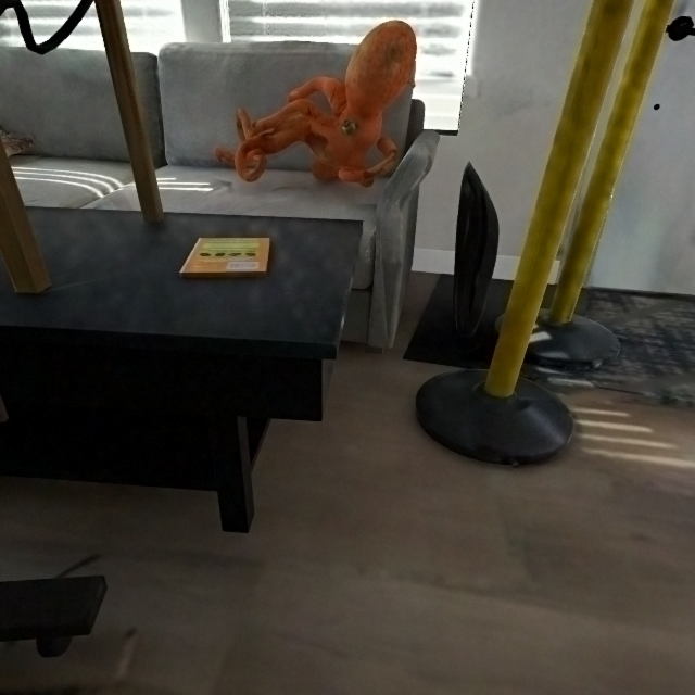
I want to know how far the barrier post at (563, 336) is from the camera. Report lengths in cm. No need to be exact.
140 cm
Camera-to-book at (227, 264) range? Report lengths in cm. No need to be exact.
80 cm
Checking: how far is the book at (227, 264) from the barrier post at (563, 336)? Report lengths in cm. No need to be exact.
101 cm
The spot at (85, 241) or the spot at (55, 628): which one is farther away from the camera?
the spot at (85, 241)
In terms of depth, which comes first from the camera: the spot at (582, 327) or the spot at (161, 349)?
the spot at (161, 349)
